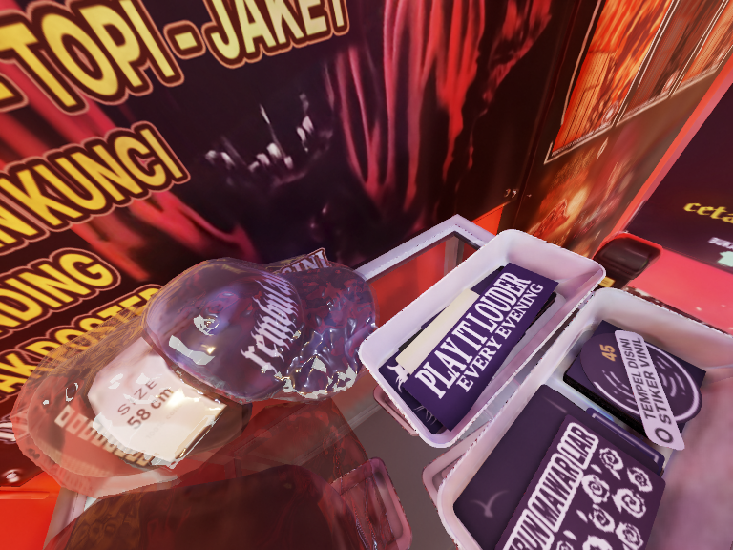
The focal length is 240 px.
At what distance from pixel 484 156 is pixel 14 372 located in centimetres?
67.8

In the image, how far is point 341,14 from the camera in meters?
0.225

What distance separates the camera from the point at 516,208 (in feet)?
1.865

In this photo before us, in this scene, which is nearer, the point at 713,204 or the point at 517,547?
the point at 517,547

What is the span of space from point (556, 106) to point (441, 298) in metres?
0.460

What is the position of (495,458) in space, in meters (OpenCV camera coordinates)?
(0.078, 0.111, 0.148)

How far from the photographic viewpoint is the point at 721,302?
1013 mm

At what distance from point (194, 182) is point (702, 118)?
1498 mm

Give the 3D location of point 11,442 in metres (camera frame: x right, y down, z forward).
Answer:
(-0.446, 0.211, 0.307)

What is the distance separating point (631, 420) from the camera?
0.154 m

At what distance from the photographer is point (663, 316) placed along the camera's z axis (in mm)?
165

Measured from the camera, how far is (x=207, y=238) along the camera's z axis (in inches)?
11.09

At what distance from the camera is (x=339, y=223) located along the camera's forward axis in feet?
1.176

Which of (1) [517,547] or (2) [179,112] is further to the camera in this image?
(2) [179,112]

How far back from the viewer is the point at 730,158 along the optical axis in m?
0.817

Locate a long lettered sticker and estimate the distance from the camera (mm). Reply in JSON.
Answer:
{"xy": [505, 299], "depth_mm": 216}

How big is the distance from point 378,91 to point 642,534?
0.390 metres

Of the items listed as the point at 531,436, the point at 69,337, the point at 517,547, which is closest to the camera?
the point at 517,547
